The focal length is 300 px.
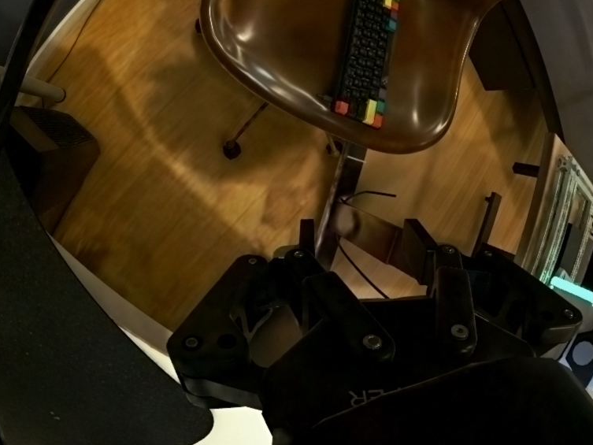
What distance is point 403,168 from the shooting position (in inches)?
44.77

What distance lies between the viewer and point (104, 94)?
69.5cm

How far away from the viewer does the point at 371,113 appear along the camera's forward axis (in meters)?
0.458

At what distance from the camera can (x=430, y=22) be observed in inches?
19.49

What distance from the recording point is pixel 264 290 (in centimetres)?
11.7

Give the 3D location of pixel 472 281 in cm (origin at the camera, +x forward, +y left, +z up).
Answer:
(11.5, -7.6, -2.7)

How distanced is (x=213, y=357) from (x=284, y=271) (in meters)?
0.054

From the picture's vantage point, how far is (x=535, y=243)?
0.352 metres

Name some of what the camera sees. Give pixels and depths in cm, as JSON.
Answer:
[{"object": "black keyboard", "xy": [376, 19], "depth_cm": 42.3}]

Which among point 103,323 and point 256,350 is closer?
point 103,323

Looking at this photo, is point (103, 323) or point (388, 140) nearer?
point (103, 323)

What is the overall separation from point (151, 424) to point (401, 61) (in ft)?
2.169

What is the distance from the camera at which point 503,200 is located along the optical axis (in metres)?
1.486

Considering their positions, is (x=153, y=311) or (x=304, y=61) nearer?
(x=304, y=61)

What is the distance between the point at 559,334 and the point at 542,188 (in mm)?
387

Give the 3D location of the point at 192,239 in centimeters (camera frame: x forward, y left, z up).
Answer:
(91.8, 33.1, -5.8)

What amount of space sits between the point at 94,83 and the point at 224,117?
1.387 ft

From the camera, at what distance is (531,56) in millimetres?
817
